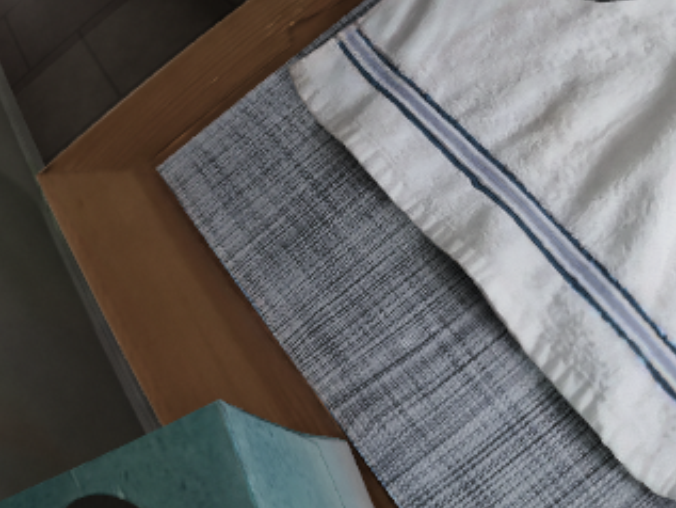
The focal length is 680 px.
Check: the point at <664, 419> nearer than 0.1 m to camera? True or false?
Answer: False
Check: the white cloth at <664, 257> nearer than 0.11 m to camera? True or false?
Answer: False
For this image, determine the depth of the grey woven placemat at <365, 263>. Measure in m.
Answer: About 0.330 m
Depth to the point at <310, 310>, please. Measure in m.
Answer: About 0.329 m
